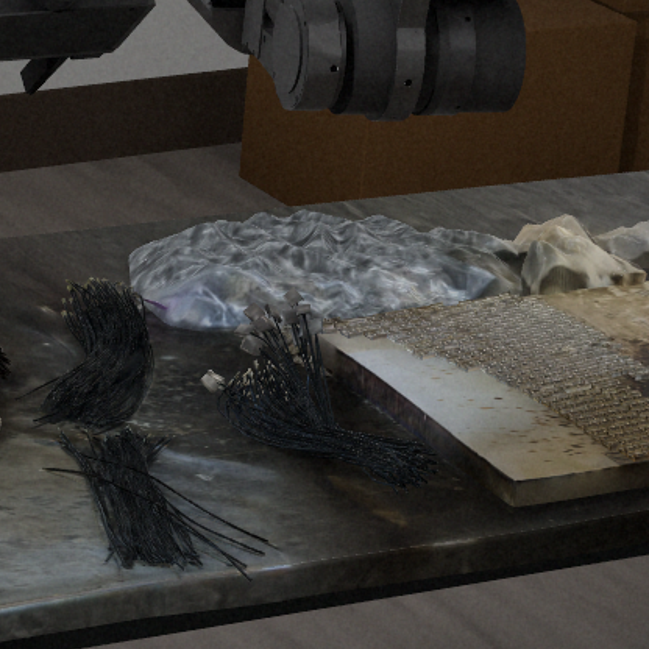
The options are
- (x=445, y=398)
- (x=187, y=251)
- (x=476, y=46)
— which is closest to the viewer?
(x=476, y=46)

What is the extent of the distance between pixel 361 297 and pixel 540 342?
0.635ft

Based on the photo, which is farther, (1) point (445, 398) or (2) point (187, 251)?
(2) point (187, 251)

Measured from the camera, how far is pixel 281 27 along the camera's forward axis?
7.235ft

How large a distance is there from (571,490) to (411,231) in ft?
1.82

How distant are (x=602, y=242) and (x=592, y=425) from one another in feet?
1.72

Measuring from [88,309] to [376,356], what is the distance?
0.26 m

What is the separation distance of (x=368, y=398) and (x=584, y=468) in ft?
0.81

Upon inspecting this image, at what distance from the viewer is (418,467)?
2765 mm

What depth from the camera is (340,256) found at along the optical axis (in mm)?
3255

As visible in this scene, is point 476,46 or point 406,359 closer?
point 476,46

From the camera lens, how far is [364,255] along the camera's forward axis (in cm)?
325.6

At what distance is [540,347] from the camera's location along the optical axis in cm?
308.9

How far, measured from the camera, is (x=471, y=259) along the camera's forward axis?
3274 millimetres

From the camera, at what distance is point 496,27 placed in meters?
2.20

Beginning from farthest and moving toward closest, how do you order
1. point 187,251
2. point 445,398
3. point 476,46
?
point 187,251, point 445,398, point 476,46

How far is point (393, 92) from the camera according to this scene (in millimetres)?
2183

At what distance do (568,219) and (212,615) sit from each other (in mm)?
790

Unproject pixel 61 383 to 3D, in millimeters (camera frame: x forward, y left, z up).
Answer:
(2910, 221, -49)

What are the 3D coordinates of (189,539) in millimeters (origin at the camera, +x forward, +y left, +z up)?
(2688, 105, -167)

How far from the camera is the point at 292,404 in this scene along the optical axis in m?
2.91

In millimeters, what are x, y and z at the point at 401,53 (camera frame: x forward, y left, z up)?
(2174, -48, 169)
